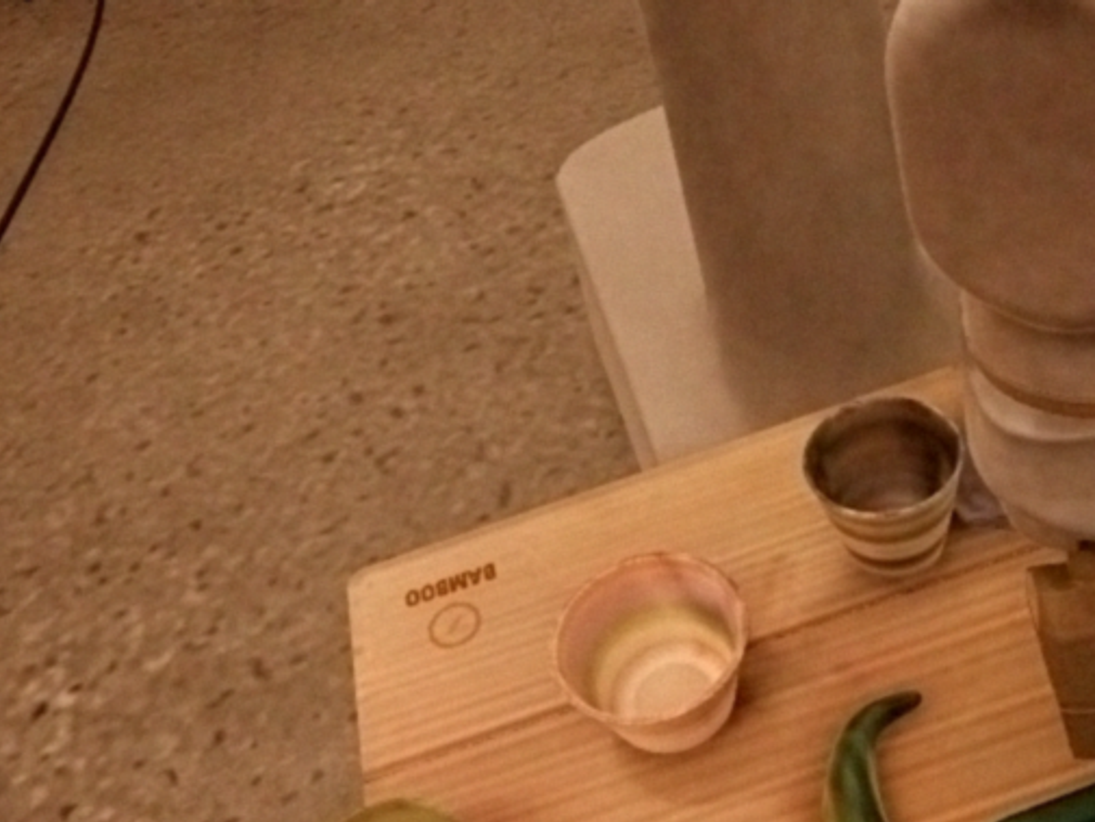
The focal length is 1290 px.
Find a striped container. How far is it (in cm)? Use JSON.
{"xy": [907, 499], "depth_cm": 69.8}
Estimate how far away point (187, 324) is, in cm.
176.7
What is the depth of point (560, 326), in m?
1.594
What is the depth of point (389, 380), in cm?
159.2
